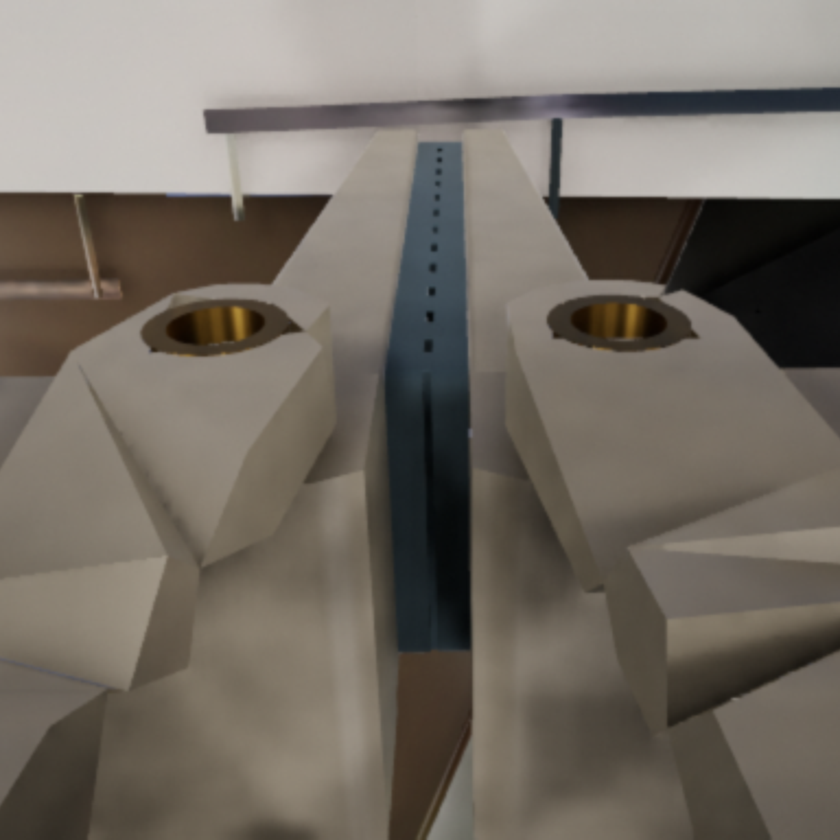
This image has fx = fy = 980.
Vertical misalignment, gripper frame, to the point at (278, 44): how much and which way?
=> 1.7 centimeters up.
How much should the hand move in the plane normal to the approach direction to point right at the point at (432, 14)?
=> 0.1 centimeters left, 2.0 centimeters up.
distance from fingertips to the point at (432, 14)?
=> 2.4 centimeters.
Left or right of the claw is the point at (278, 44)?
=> Left.
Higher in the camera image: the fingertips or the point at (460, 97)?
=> The point at (460, 97).
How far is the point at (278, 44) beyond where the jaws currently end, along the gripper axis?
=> 1.4 centimeters.
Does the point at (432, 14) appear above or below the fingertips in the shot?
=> Above.
